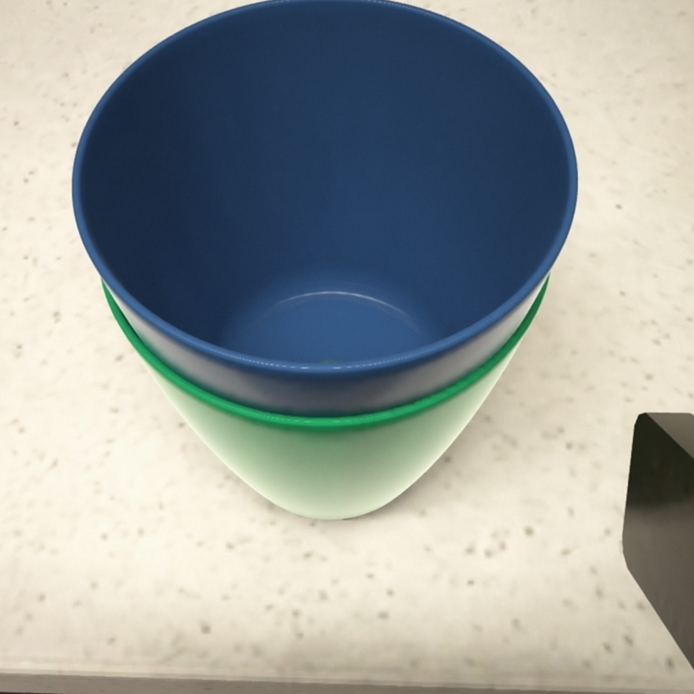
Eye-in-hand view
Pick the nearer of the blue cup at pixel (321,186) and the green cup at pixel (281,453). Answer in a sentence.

Of the two, the blue cup at pixel (321,186) and the green cup at pixel (281,453), the one nearest the camera is the green cup.

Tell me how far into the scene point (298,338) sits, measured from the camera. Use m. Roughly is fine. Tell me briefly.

The distance from the camera to point (298,338) is 0.19 metres.

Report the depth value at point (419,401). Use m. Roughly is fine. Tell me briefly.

In camera coordinates, point (419,401) has a depth of 0.12 metres.

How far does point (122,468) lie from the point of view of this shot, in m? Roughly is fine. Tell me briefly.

The camera is separated from point (122,468) by 0.20 metres.

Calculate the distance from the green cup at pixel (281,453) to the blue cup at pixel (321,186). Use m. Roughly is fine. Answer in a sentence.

The distance from the green cup at pixel (281,453) to the blue cup at pixel (321,186) is 0.07 metres.

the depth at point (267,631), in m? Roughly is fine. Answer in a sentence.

From the viewpoint of this photo, point (267,631) is 0.18 metres away.

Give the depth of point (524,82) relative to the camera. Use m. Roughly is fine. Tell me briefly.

Point (524,82) sits 0.14 metres from the camera.

